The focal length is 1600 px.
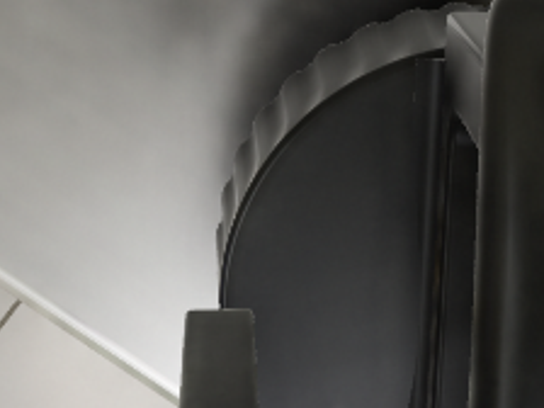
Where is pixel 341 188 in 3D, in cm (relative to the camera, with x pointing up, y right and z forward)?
(0.2, 0.8, 19.4)

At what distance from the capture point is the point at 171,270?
22.0 centimetres

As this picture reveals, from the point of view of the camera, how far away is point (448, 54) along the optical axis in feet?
0.609

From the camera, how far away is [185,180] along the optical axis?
0.215 metres

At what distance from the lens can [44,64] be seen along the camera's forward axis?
0.688ft

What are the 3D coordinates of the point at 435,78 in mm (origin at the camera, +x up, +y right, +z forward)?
(15, 19, 189)

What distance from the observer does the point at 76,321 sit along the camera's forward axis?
22.2 cm

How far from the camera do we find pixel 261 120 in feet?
0.684

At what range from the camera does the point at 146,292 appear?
221 mm

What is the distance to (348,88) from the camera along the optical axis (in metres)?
0.191

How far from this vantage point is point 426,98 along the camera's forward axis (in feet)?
0.624
